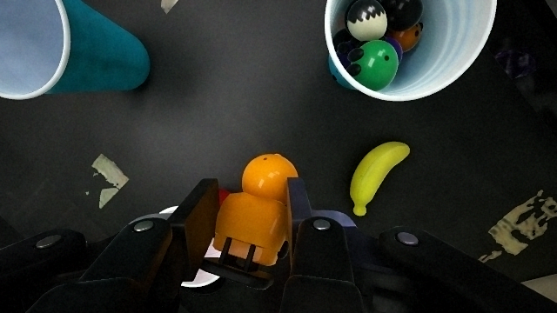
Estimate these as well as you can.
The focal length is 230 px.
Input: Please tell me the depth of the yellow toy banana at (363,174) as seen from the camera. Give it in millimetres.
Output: 244
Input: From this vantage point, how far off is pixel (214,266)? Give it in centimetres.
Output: 8.7
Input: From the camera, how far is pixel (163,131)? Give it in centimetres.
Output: 28.1
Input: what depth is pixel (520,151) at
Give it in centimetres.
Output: 25.1
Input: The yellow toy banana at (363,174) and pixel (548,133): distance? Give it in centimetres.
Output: 20.5
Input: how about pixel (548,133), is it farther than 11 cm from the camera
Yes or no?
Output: yes
